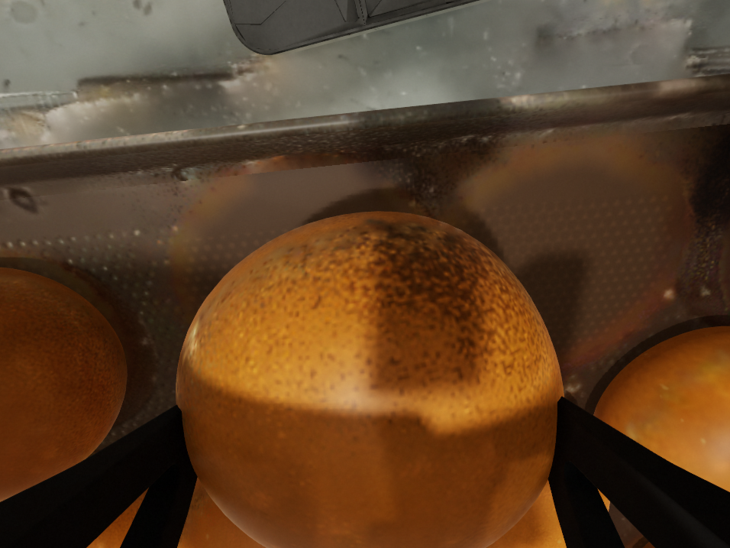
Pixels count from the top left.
**Question:** depth of pixel (373, 179) relative to the orange bun at pixel (355, 393), how much more
(Unit: millimeters) Answer in JSON.
**Answer:** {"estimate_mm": 87}

**Question:** Pixel (544, 163) and pixel (177, 418): which is further from the camera? Answer in JSON.
**Answer:** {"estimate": "pixel (544, 163)"}

**Question:** I want the depth gap: how far behind pixel (459, 535) is pixel (33, 447)? (Unit: millimeters) Answer in JSON.
**Answer:** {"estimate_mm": 60}

**Question:** i need the depth for pixel (597, 457)
(Unit: millimeters) Answer in JSON.
**Answer:** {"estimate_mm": 80}

